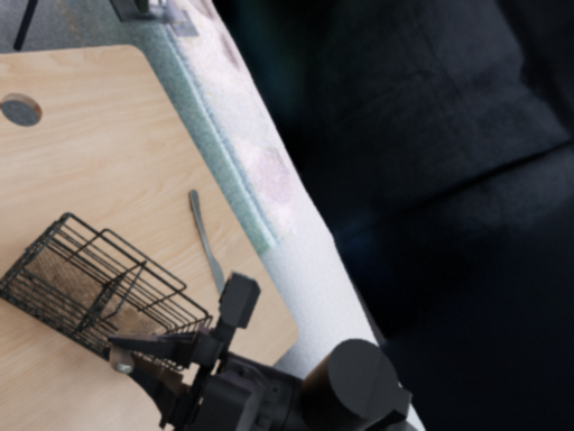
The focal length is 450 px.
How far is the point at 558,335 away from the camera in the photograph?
1253mm

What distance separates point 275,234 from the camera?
69.37 inches

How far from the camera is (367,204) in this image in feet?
5.207

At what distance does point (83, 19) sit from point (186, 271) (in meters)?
1.190

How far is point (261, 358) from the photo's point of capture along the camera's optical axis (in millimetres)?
748

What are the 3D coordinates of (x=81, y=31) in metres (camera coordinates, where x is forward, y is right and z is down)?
(1.474, -0.666, -0.594)

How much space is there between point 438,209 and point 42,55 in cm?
115.7

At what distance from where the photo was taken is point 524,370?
1.348m

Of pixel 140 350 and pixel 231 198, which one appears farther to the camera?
pixel 231 198

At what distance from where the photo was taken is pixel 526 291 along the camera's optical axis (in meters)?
1.297

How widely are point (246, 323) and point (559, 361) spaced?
1249mm

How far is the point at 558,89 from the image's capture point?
3.751 ft

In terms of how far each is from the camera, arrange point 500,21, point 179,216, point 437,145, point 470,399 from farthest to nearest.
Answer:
point 470,399
point 437,145
point 500,21
point 179,216

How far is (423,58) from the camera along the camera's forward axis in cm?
131.2

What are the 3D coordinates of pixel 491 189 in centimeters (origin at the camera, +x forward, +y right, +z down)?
(132.5, 59.6, -7.7)

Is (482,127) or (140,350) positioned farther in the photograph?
(482,127)

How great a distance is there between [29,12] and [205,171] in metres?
0.831
